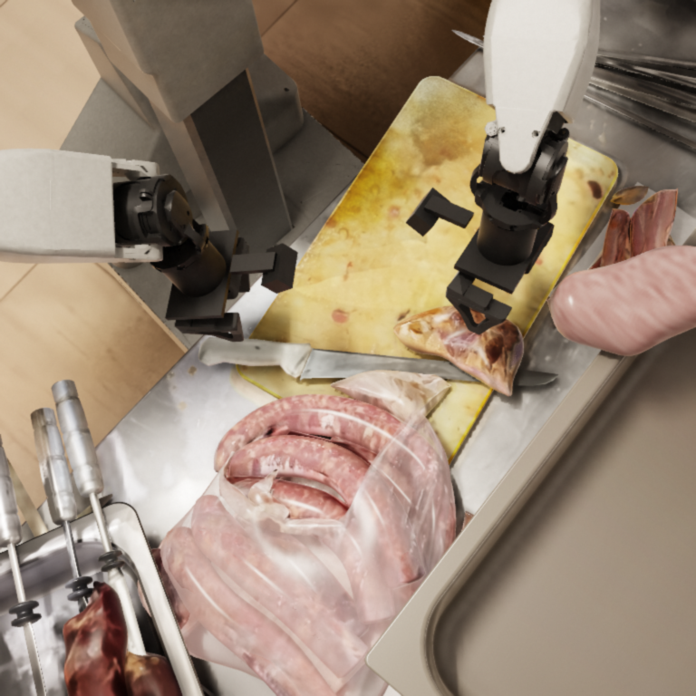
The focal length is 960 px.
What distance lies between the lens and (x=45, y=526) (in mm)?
1151

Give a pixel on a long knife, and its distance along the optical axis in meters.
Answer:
(291,355), 1.159 meters

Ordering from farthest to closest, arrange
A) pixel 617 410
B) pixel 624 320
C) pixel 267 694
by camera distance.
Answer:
pixel 267 694 → pixel 617 410 → pixel 624 320

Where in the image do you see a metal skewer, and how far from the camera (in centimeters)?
(623, 66), 127.9 centimeters

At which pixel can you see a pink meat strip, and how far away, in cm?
(660, 218), 117.7 cm

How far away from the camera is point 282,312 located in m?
1.201

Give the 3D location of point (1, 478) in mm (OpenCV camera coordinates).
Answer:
(-386, 146, 1067)

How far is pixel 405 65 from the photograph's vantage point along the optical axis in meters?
2.248

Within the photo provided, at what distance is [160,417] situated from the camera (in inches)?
46.63

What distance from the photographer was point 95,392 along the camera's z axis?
2.043m

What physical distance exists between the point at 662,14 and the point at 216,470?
0.864 meters

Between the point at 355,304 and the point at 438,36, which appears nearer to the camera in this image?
the point at 355,304

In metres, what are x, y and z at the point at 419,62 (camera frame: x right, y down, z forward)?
(0.167, -0.668, 2.248)

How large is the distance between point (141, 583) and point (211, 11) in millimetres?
686

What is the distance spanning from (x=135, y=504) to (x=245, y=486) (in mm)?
159

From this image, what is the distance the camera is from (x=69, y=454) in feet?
3.499

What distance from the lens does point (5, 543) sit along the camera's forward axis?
41.08 inches

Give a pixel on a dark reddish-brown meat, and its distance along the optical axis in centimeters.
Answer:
(91,630), 98.8 centimeters

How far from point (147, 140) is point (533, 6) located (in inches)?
39.28

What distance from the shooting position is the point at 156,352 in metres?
2.063

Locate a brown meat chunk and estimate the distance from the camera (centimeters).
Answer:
(446, 339), 113.6 centimeters

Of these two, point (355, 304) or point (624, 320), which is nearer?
point (624, 320)
